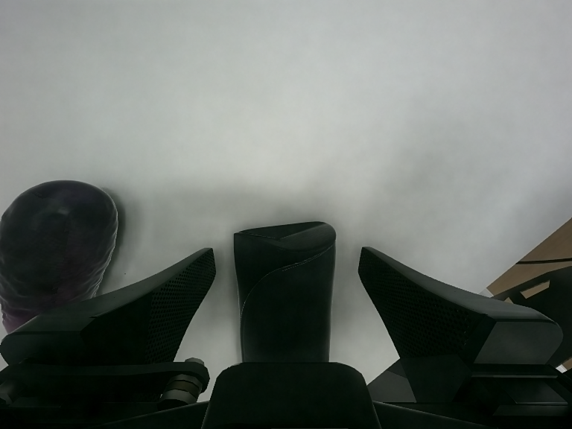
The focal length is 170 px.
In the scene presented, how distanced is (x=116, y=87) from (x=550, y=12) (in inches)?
11.13

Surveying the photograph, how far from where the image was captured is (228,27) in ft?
0.355

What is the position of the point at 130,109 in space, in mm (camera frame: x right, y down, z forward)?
(-106, -72, 117)

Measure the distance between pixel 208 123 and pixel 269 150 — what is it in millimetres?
45

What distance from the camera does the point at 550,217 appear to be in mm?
131

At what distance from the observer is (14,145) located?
0.121 meters

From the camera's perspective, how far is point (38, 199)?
86 mm

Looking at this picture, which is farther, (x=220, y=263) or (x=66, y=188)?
(x=220, y=263)

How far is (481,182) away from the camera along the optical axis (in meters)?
0.126

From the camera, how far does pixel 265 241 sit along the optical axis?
117mm

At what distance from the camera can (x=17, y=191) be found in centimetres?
12.7

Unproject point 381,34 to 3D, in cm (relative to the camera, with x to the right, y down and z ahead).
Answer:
(6.1, -11.5, 10.9)

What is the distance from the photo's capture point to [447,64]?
0.367 ft

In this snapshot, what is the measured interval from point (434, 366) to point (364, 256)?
2.21 inches

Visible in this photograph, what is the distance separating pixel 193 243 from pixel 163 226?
0.085 feet

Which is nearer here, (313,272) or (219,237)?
(313,272)
